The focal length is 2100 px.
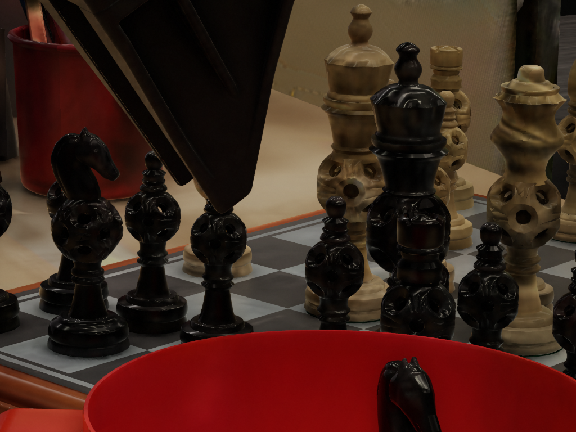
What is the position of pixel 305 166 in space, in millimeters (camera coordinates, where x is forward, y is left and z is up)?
(1192, -10, 28)

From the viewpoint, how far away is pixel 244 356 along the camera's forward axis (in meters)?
0.602

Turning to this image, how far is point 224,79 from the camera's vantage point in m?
0.620

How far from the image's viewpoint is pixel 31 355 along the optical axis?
2.551ft

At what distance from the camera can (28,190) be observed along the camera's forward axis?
1.119 m

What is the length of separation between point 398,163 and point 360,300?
0.326 feet

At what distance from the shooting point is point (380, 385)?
0.567 m

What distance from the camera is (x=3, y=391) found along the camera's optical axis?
2.454 ft

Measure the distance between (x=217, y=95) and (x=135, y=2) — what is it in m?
0.048

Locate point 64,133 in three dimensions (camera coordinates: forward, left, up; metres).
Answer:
(1.087, 0.116, 0.043)

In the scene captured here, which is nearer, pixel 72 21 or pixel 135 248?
pixel 72 21

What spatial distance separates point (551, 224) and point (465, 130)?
23.0 centimetres

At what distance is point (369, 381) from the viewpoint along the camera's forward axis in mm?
609

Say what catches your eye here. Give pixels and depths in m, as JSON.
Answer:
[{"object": "black pawn", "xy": [164, 306], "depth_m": 0.809}, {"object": "black rook", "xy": [422, 275], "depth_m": 0.665}, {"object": "black knight", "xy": [100, 232], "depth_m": 0.787}]

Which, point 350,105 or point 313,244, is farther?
point 313,244

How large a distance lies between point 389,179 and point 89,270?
119mm

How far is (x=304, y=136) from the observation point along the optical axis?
1272mm

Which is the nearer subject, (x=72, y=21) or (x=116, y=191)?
(x=72, y=21)
